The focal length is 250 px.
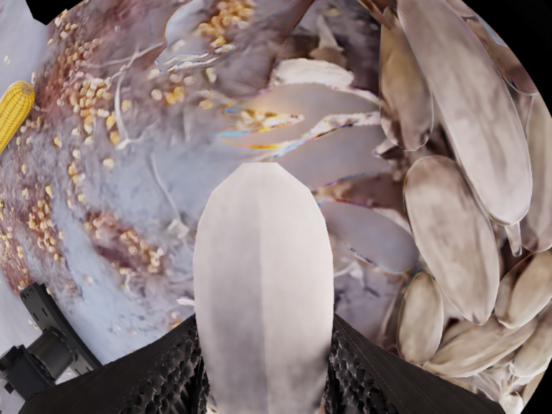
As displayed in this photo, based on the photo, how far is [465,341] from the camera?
19.5 cm

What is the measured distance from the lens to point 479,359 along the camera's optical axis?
0.17 m

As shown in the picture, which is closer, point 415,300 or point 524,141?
point 524,141

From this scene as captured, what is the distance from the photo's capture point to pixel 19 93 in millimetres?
157

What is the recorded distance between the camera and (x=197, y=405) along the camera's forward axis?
6.1 centimetres

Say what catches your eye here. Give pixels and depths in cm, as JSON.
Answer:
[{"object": "unhusked corn ear", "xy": [279, 237], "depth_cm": 5.5}]

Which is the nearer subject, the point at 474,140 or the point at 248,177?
the point at 248,177

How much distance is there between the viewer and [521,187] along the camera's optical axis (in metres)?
0.13

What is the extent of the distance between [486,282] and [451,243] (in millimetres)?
65

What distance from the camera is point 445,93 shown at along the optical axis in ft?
0.44

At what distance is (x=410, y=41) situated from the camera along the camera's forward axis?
137 mm

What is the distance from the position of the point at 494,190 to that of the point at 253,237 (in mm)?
195

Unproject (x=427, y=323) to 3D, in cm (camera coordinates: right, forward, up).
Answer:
(15.2, 20.1, -11.8)

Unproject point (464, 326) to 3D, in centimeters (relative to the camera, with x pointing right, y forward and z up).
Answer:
(23.9, 22.9, -15.1)

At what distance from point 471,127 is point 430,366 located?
24.2 cm

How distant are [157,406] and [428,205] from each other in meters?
0.20

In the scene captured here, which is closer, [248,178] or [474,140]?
[248,178]

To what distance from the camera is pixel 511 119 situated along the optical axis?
0.365ft
